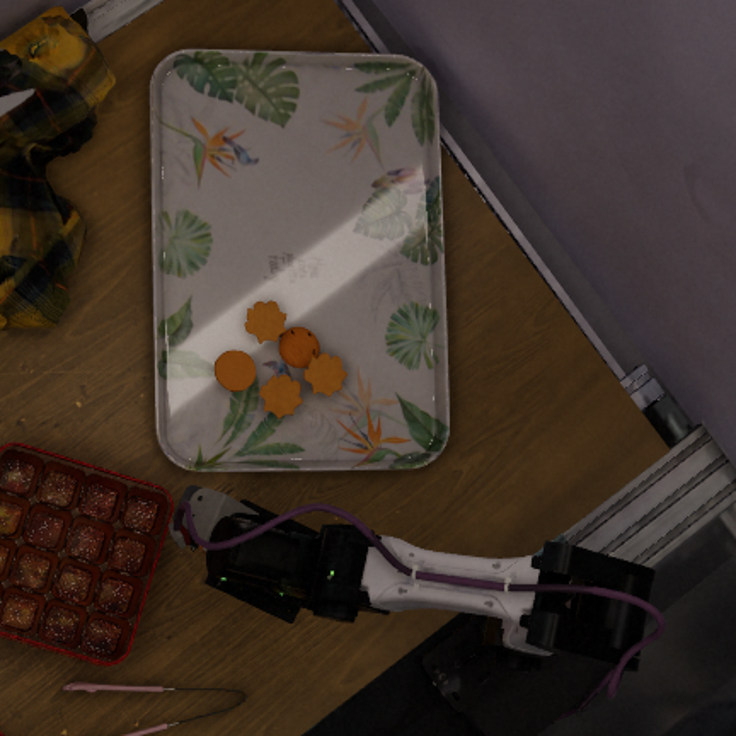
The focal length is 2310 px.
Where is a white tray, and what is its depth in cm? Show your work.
Position in the image: (310, 172)
Edges: (295, 51), (303, 471)
Apparent size = √((303 − 295)² + (471 − 51)²) = 420 px
Physical size ≈ 44.8 cm
Distance from the camera = focal length × physical size ÷ apparent size = 2310 × 44.8 ÷ 420 = 246.4 cm
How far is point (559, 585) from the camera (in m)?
1.974
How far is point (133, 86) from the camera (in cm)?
242.3
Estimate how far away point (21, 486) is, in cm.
232.9
